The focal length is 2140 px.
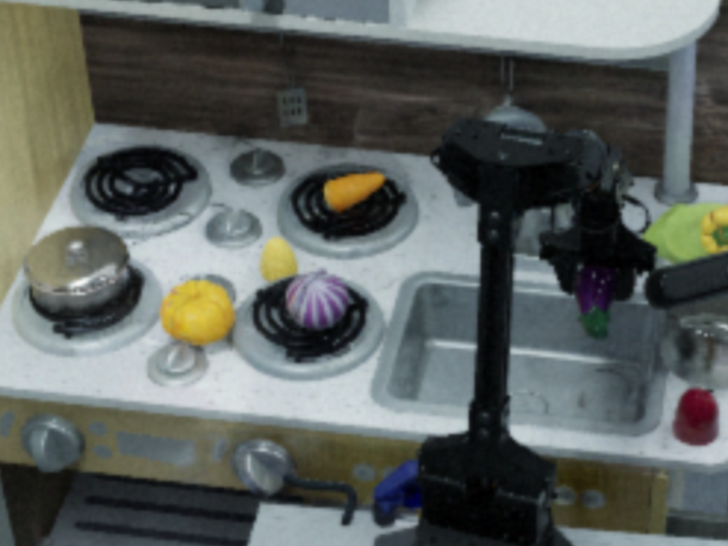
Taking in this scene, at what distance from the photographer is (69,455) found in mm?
1920

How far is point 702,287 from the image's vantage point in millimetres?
1388

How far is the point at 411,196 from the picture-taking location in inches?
80.61

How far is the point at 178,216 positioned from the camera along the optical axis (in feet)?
6.686

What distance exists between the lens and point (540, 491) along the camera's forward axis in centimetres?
154.3

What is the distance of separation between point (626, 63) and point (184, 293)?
0.464 m

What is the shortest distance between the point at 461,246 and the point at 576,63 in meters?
0.203

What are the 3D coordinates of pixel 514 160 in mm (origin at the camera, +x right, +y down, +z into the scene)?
(101, -75, 1437)

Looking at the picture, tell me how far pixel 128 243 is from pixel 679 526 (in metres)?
0.581

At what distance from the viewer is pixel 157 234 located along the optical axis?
1961 millimetres

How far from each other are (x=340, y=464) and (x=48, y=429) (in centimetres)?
25.8

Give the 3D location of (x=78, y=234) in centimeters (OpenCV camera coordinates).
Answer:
(-25.4, -3.4, 194.5)

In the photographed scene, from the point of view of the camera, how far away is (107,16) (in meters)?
2.085

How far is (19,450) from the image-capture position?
194.6 cm
